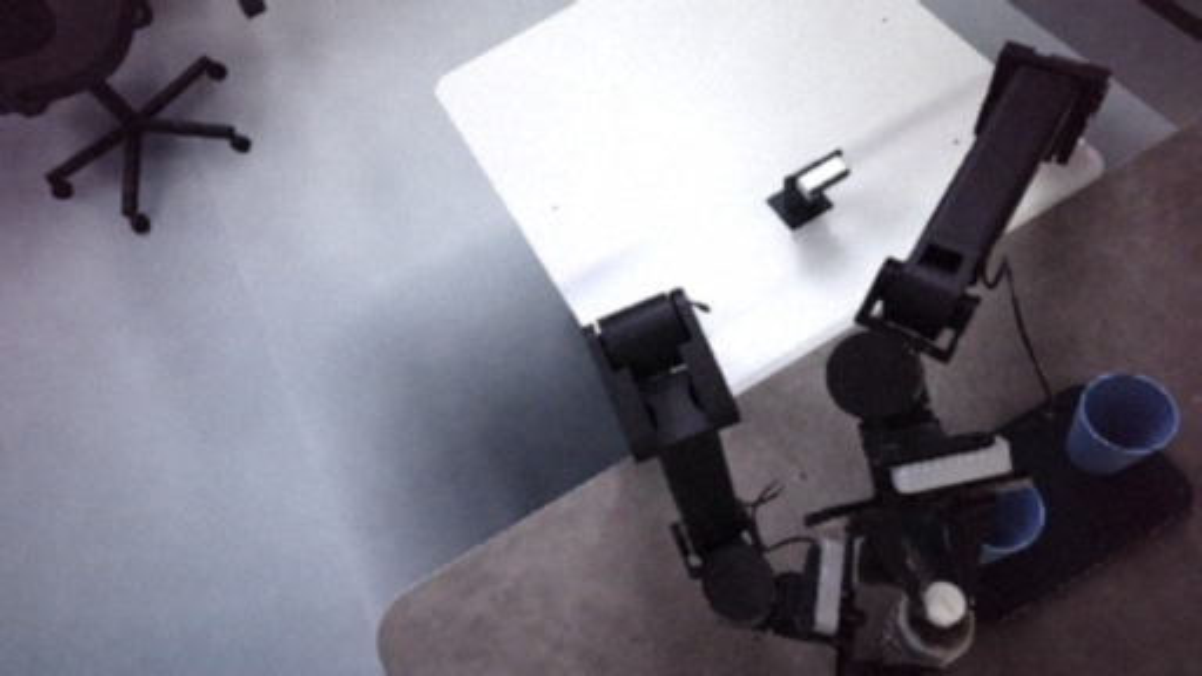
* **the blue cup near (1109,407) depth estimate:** 33.6 inches
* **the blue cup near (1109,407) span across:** 4.4 inches
